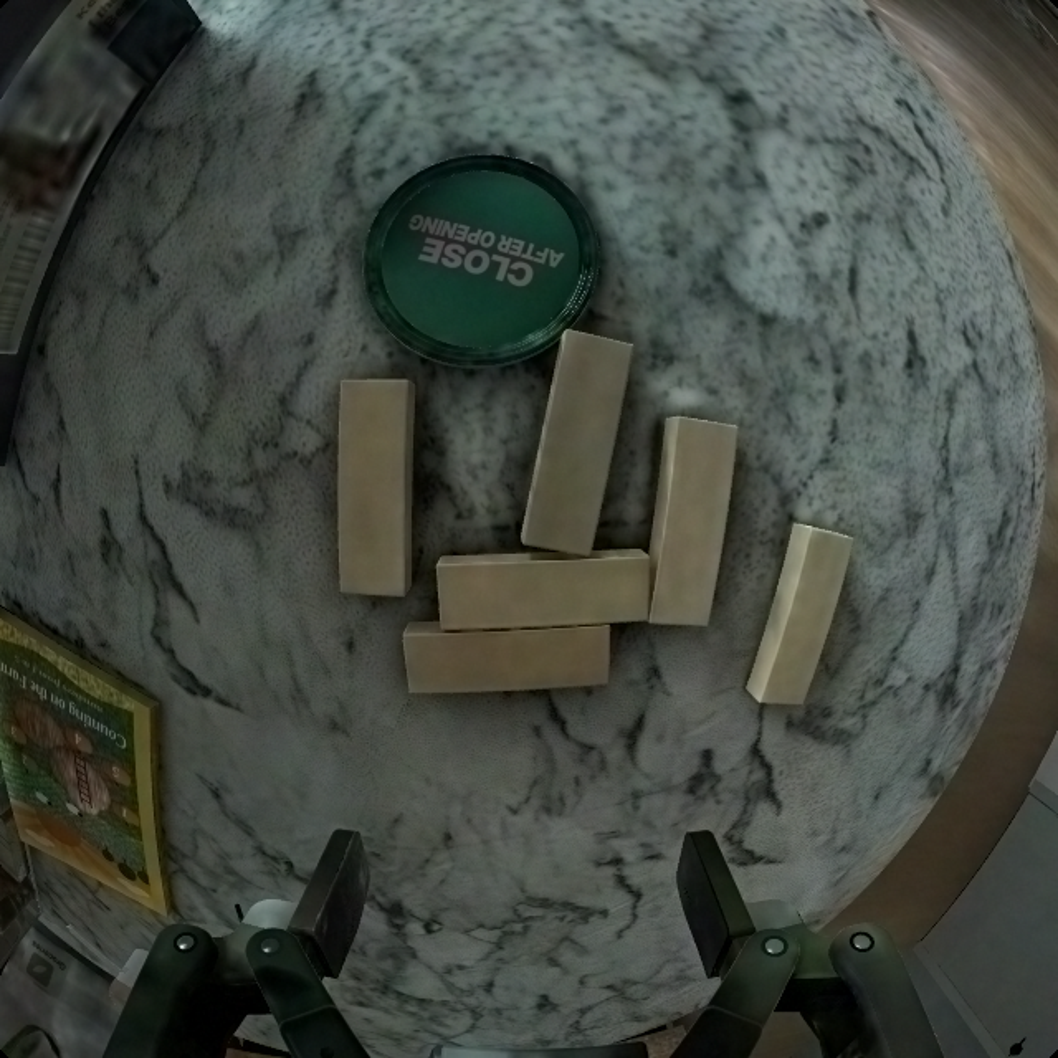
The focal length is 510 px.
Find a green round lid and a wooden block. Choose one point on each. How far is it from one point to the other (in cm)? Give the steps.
Green round lid: pixel (478, 250), depth ≈ 16.6 cm
Wooden block: pixel (691, 490), depth ≈ 17.3 cm
Offset across the image ≈ 11.5 cm
Depth offset = 17.3 - 16.6 = 0.7 cm
Total distance = sqrt(offset across the image^2 + depth offset^2) = sqrt(11.5^2 + 0.7^2) = 11.5 cm
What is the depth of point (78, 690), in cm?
18.1
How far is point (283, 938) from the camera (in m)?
0.071
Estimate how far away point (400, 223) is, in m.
0.163
